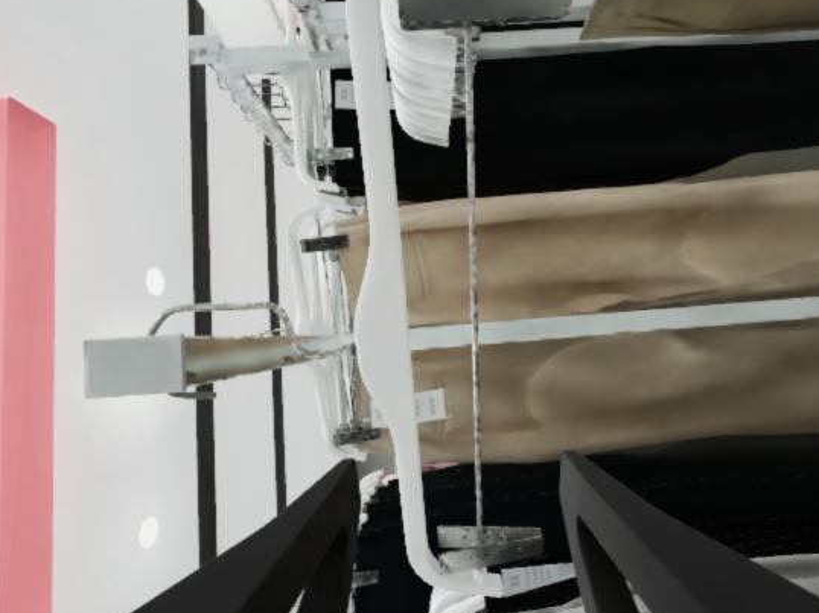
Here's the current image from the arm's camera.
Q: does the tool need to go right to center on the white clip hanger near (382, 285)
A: no
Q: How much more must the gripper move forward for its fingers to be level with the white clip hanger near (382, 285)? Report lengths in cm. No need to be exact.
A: 10 centimetres
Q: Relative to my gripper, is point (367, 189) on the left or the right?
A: left
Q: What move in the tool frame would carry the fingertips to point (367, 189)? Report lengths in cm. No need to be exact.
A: left by 3 centimetres, up by 5 centimetres, forward by 10 centimetres
